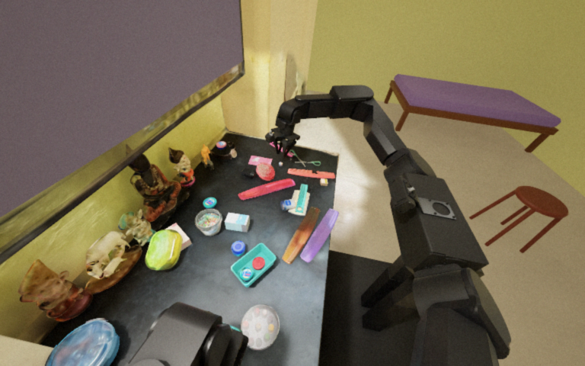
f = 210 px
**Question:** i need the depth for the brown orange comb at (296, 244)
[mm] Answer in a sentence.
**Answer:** The picture puts the brown orange comb at (296, 244) at a depth of 635 mm.

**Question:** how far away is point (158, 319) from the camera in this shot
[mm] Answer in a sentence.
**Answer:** Point (158, 319) is at a depth of 237 mm.

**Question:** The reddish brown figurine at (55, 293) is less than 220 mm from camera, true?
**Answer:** nope

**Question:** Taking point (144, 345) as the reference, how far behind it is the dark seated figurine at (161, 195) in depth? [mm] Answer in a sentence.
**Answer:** With point (144, 345) set to zero depth, the dark seated figurine at (161, 195) sits at 405 mm.

